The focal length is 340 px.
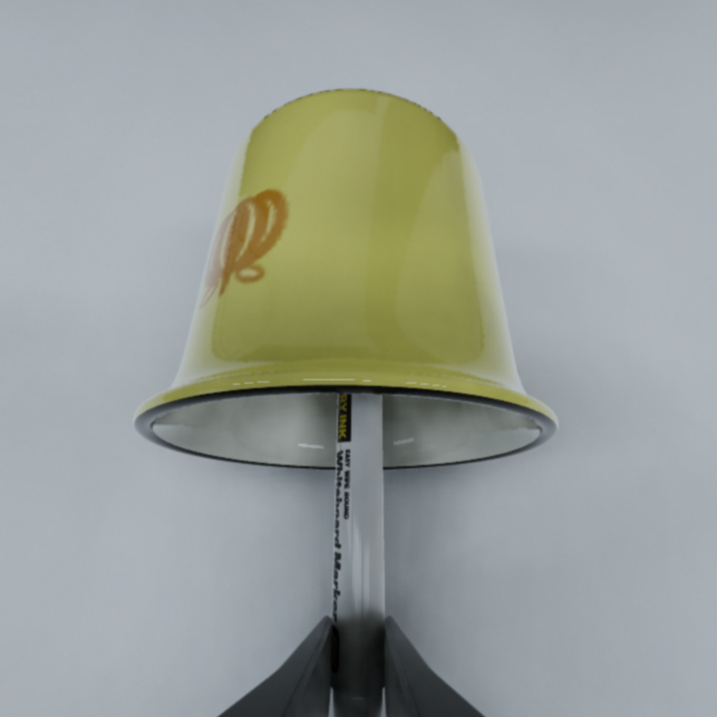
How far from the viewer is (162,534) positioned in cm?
13.0

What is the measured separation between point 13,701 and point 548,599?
17.4cm

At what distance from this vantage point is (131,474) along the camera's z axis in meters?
0.138

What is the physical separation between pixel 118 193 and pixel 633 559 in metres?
0.293

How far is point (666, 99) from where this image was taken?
0.209 metres

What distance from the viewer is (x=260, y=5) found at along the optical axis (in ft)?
0.855

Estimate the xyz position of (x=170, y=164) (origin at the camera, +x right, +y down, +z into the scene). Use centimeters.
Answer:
(-11.0, -11.6, 19.8)

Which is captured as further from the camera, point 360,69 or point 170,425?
point 360,69

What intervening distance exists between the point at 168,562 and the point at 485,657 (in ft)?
0.367

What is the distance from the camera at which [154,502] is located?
134 millimetres

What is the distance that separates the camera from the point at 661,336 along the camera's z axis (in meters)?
0.151

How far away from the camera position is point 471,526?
12.7 centimetres

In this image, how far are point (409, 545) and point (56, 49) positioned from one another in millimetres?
397

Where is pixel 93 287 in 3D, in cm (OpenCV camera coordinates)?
(-12.9, -3.6, 16.9)

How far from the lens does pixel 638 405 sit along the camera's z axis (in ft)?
0.461

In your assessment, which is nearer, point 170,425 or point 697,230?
point 170,425

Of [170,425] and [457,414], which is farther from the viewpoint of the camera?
[457,414]
